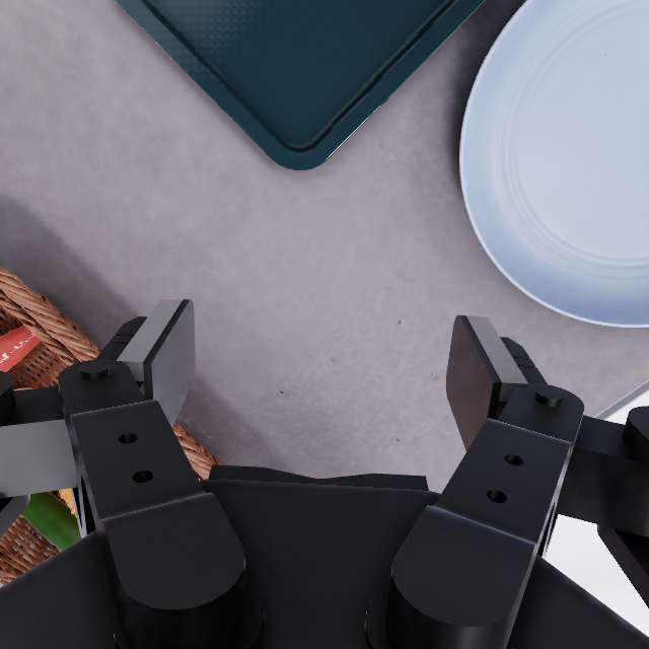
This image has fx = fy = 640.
Distance of the spot at 386,477 from the lens? Measure in centimetres. 9.2 cm
does the spot at 545,133 sit further than 80 cm away from the lens
Reply YES or NO. NO
Is it more than 6 cm from the camera to the spot at 366,480? Reply YES or NO. YES
I'd like the distance from the camera to the spot at 271,51. Measure in centimetres. 35.3 cm
